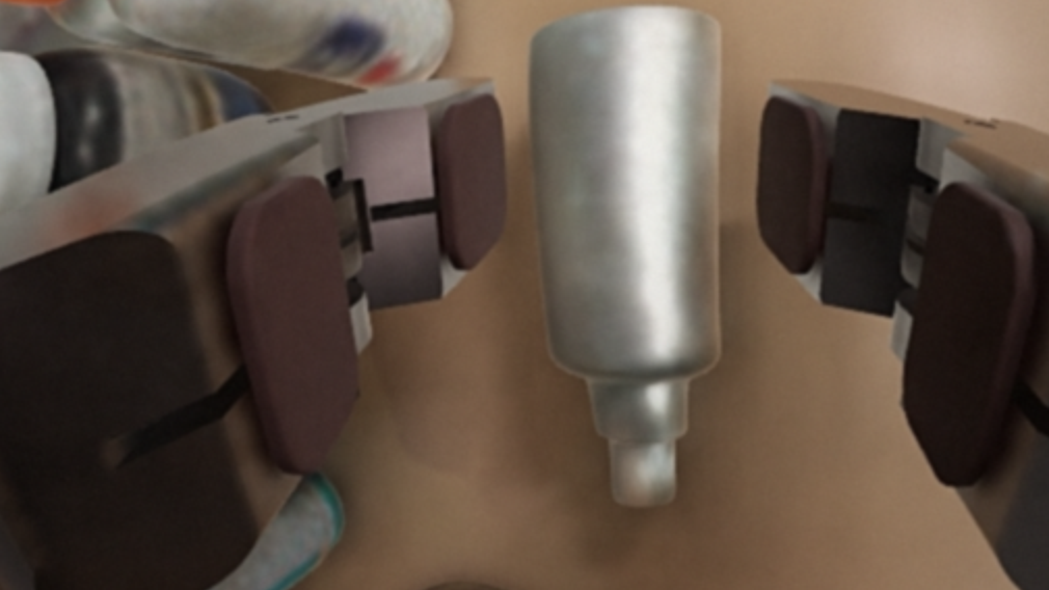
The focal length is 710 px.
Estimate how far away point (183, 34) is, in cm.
11.3
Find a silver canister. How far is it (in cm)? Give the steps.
Position in the image: (626, 223)
Edge pixels: (538, 256), (718, 256)
Size in the image = 718 − 538 = 180 px
True size ≈ 4.2 cm
Depth = focal length × true size ÷ size in the image = 710 × 4.2 ÷ 180 = 16.6 cm
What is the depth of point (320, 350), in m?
0.07
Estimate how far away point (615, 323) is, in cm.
15.3
